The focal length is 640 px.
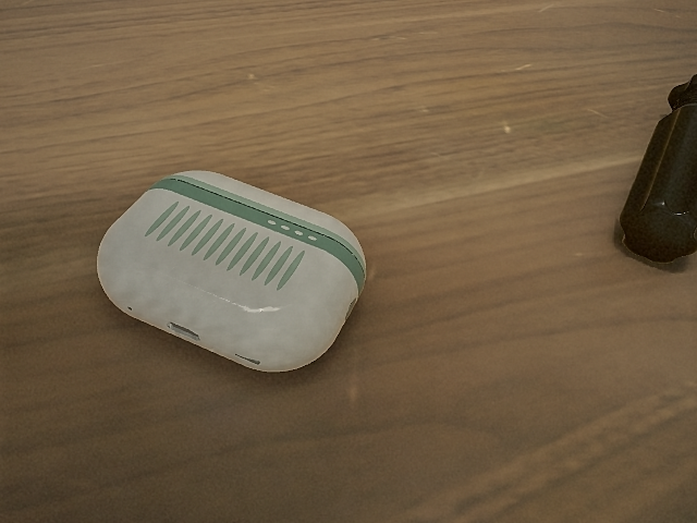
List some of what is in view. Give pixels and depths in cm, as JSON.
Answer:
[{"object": "white case", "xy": [246, 302], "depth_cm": 13.5}]

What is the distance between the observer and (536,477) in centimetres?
13.8

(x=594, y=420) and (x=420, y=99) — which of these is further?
(x=420, y=99)

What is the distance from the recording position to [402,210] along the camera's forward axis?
0.627 feet

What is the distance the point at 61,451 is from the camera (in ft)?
0.427

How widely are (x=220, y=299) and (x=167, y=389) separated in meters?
0.025

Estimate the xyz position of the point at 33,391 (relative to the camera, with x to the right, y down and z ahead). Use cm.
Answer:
(-6.8, 2.8, 13.8)

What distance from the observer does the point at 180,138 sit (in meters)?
0.203

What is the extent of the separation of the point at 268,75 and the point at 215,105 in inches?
1.06

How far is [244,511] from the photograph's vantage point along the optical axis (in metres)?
0.126

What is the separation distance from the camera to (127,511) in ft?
0.405

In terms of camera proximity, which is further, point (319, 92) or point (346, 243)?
point (319, 92)

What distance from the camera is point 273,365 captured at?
0.138 metres

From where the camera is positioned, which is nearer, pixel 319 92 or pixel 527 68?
pixel 319 92

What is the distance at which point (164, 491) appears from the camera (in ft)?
0.416

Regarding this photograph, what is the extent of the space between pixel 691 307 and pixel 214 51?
0.598 ft

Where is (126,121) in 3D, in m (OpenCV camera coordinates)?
(-0.071, -0.045, 0.206)

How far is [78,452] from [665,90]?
24.7 centimetres
